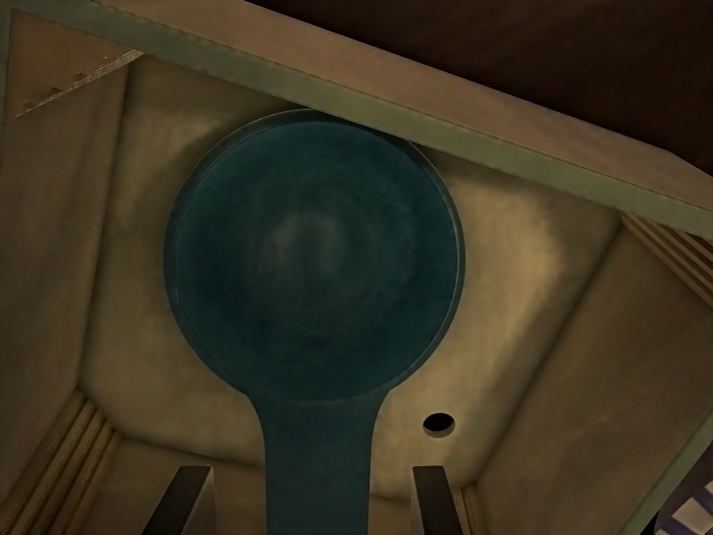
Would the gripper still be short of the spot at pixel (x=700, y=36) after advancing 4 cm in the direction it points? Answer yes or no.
No
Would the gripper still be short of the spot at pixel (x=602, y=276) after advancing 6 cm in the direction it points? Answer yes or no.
No
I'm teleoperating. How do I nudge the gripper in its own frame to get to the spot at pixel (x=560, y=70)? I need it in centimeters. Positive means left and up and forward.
-5.7, 9.6, 2.2
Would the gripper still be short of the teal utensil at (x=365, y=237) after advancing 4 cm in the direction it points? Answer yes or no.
No
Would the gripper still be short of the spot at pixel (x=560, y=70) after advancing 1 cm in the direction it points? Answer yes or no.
Yes
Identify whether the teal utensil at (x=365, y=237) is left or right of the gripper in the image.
right
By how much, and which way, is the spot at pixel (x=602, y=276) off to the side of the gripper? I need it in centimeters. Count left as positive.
-7.3
